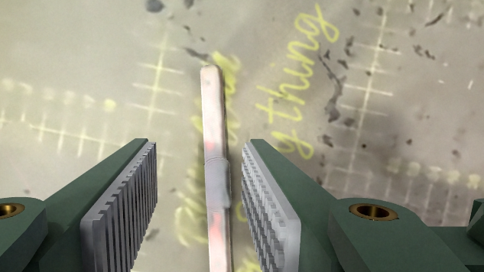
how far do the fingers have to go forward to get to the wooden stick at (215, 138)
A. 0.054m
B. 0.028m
A
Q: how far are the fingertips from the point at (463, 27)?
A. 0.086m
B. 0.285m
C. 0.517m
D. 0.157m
D
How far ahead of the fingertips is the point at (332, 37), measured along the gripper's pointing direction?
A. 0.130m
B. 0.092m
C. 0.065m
C
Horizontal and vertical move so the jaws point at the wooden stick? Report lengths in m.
right by 0.007m / up by 0.002m
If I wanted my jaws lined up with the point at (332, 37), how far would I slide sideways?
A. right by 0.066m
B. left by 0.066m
A
